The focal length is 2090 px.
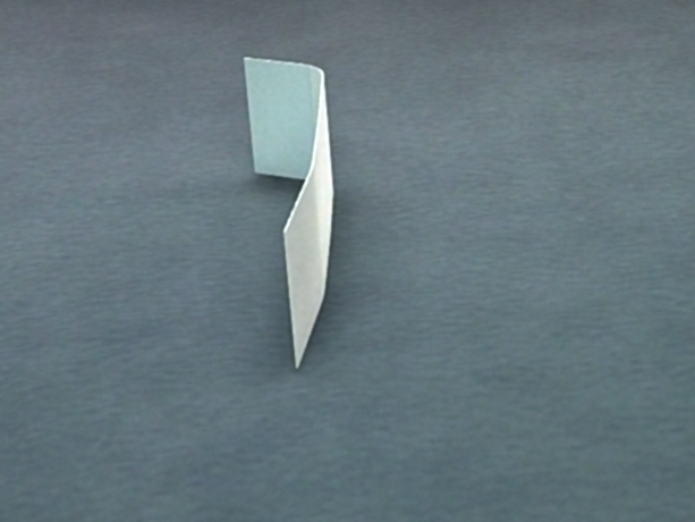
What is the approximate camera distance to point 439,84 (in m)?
0.338

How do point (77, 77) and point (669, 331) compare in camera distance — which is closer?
point (669, 331)

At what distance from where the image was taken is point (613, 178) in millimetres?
296

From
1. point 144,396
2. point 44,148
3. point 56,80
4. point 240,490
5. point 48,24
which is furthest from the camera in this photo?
point 48,24

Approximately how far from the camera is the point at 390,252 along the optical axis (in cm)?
27.8

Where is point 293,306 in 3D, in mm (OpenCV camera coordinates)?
(-6, 5, 246)

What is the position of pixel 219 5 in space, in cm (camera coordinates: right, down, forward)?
(-2.4, -4.8, 38.8)

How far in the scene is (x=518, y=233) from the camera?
28.1cm

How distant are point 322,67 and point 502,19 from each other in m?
0.037

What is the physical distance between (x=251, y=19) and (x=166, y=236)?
3.86 inches

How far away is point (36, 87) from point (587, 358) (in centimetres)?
13.9

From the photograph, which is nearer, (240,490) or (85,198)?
(240,490)

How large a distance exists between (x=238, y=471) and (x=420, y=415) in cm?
2.3

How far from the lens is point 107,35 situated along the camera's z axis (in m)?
0.376

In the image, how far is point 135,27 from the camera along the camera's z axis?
379 mm

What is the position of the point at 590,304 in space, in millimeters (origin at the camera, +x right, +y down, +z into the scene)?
(30, 5, 259)

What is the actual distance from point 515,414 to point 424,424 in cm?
1.0

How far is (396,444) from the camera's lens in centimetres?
23.1

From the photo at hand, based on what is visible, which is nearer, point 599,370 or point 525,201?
point 599,370

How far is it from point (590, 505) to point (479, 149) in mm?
104

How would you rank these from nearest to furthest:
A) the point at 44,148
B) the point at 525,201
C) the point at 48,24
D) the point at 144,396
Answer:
the point at 144,396 → the point at 525,201 → the point at 44,148 → the point at 48,24

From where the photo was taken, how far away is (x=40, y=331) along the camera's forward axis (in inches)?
10.38

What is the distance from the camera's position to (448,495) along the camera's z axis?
0.220 m
